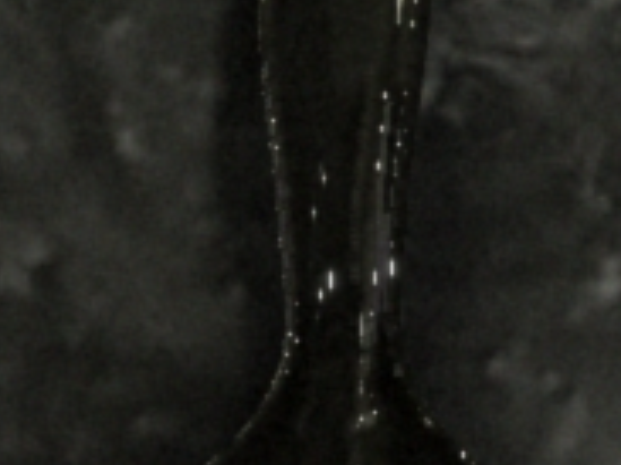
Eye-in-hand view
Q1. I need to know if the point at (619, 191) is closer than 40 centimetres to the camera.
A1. Yes.

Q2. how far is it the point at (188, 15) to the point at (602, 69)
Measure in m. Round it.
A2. It's about 0.05 metres.

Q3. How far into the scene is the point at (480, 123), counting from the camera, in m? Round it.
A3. The point at (480, 123) sits about 0.18 metres away.

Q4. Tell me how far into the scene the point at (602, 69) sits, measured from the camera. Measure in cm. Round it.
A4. Around 18 centimetres.

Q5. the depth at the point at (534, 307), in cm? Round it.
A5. The camera is 17 centimetres from the point at (534, 307).

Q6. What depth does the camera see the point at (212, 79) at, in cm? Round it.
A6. I'd say 18 centimetres.

